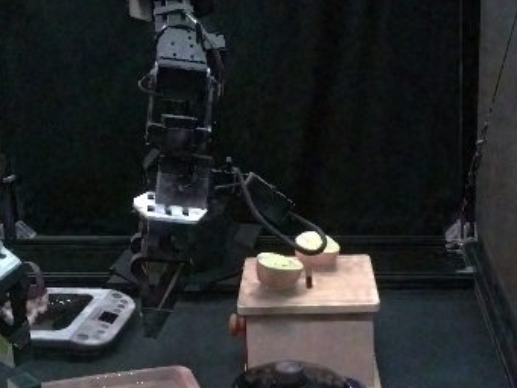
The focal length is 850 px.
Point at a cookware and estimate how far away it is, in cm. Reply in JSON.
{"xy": [257, 384], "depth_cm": 80.4}
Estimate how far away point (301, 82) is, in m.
1.348
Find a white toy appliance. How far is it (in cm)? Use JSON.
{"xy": [72, 318], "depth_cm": 105.3}
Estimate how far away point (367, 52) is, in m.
1.307
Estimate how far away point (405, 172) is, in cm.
135.2
